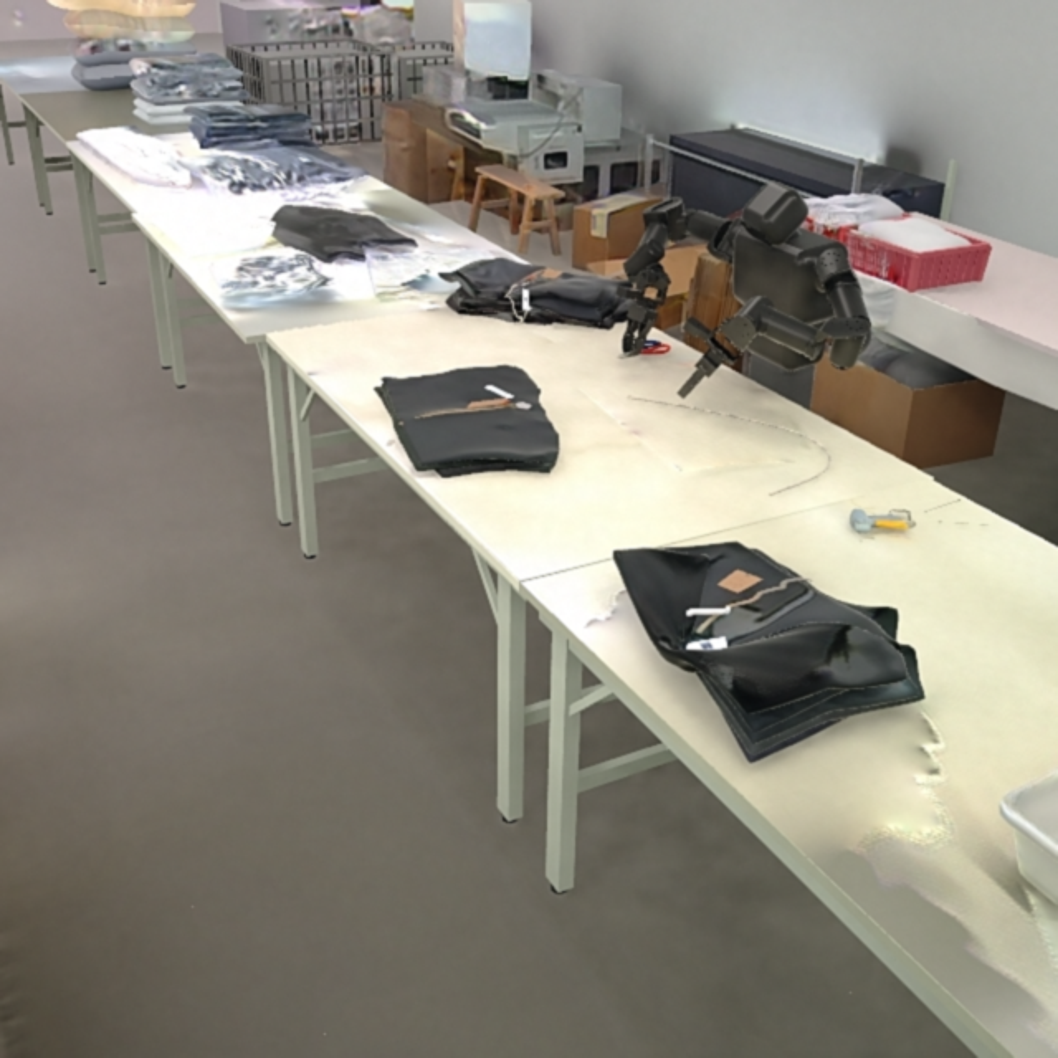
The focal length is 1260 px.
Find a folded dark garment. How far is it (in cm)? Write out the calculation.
Pixel: (442, 414)
Endpoints: (398, 416), (545, 412)
Apparent size = √((545 − 398)² + (416 − 412)²) = 147 px
True size ≈ 39.8 cm
Depth = focal length × true size ÷ apparent size = 1260 × 39.8 ÷ 147 = 341.1 cm
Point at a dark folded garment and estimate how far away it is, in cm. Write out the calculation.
Pixel: (319, 233)
Endpoints: (274, 228), (416, 246)
Apparent size = √((416 − 274)² + (246 − 228)²) = 143 px
True size ≈ 60.6 cm
Depth = focal length × true size ÷ apparent size = 1260 × 60.6 ÷ 143 = 534.0 cm
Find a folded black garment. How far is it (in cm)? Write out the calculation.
Pixel: (569, 295)
Endpoints: (438, 273), (608, 304)
Apparent size = √((608 − 438)² + (304 − 273)²) = 173 px
True size ≈ 61.5 cm
Depth = focal length × true size ÷ apparent size = 1260 × 61.5 ÷ 173 = 447.9 cm
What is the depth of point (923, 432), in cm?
500.3
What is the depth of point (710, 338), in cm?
345.6
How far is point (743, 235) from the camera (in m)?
3.716
